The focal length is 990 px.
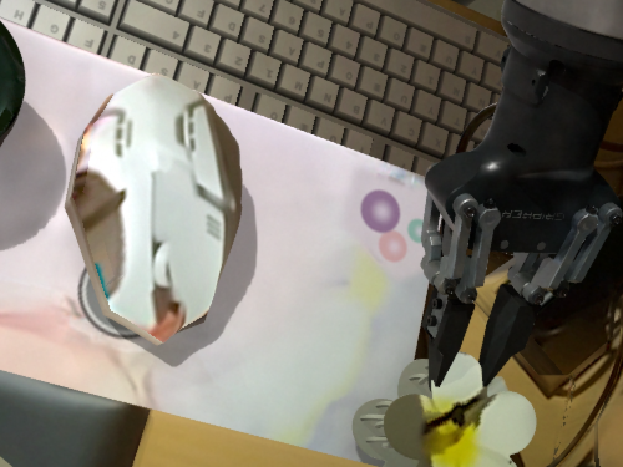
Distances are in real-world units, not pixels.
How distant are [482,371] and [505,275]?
10.8cm

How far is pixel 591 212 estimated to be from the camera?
17.67 inches

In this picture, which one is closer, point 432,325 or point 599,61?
point 599,61

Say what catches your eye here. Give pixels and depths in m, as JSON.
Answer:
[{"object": "white computer mouse", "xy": [175, 183], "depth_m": 0.478}]

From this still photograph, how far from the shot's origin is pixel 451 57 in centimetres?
63.4

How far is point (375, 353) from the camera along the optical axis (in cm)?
54.8

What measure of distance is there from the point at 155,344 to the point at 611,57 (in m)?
0.261

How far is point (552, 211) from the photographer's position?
1.473ft

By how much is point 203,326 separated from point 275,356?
4.2 centimetres

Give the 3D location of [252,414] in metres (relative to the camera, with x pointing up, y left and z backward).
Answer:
(-0.094, 0.031, -0.515)

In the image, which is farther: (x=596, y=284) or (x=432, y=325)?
(x=596, y=284)

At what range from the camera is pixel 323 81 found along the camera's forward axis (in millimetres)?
595

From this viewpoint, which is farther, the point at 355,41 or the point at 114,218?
the point at 355,41

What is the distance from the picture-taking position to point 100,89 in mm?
521

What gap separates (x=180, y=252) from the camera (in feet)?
1.582

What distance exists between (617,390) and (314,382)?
0.195 meters

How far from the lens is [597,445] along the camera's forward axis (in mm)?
585

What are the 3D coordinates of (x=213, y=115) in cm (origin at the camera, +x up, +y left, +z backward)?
(5.9, 4.9, -49.7)
